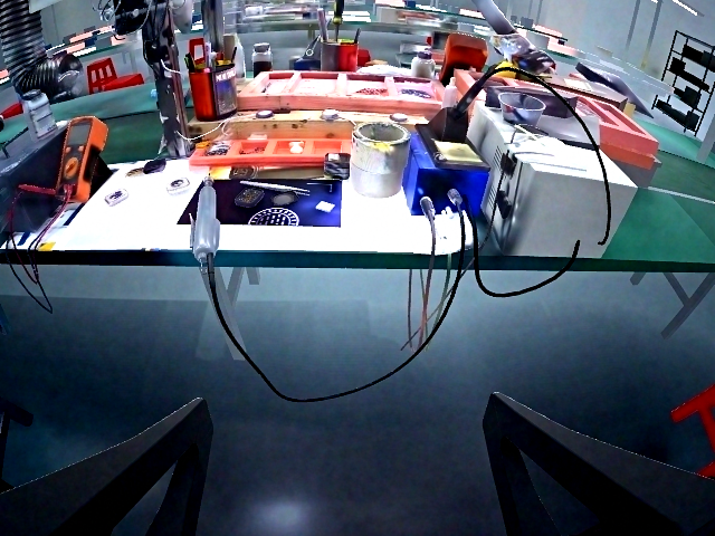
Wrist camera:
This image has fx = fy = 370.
**Question:** Quick one: the dark blue work mat near x=245, y=216 nearer the lens than the tool holder near x=218, y=88? (yes/no)
**Answer:** yes

**Question:** Which object has the greater depth, the point at x=563, y=432 or the orange narrow parts tray near x=249, y=158?
**Answer:** The orange narrow parts tray near x=249, y=158 is further.

**Question:** Would the grey electric screwdriver near x=209, y=239 be farther from the viewpoint than the point at x=530, y=66? (yes/no)
**Answer:** no

**Question:** What's the camera's distance to the pink compartment tray near x=342, y=87?
**Answer:** It's 745 millimetres away.

